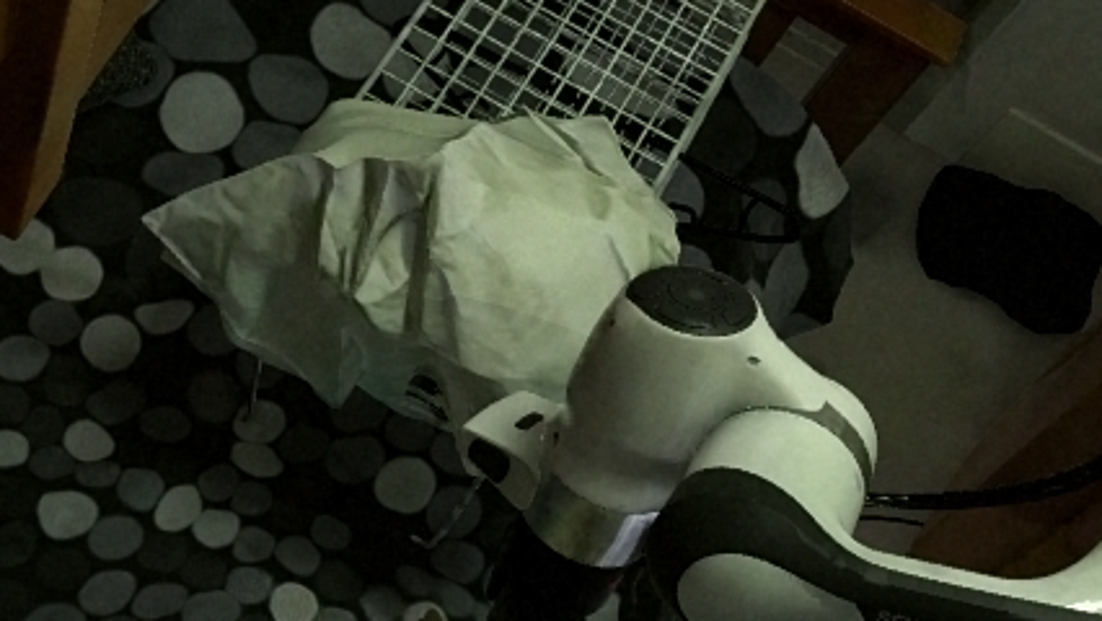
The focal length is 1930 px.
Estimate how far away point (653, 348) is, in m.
1.033
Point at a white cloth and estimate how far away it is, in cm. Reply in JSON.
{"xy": [497, 304], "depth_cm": 139.6}
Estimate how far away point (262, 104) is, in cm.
190.3
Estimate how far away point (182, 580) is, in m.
1.677
